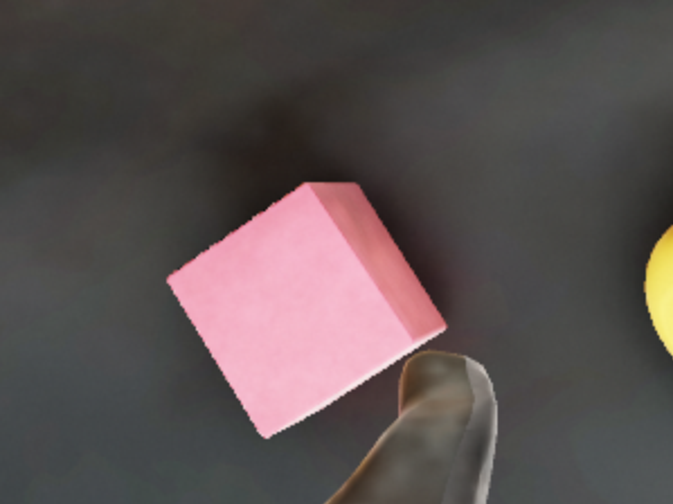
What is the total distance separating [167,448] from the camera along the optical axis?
13.34 inches

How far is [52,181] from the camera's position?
1.126 ft

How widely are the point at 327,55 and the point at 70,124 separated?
0.06 m

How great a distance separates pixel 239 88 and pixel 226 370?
67 millimetres

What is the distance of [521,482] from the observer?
31.8cm

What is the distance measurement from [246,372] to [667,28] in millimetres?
108

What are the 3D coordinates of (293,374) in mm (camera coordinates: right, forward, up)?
(-8, 293, -23)

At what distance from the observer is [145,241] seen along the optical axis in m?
0.34

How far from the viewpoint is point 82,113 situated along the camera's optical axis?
0.34m

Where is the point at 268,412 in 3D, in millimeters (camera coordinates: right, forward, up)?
(-13, 295, -31)

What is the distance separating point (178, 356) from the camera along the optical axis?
0.34 m

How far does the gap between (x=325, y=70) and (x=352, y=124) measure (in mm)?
13

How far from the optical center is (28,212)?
34.5cm

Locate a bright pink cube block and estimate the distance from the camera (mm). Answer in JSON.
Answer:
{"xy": [284, 311], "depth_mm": 293}

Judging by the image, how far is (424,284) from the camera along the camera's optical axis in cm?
32.2
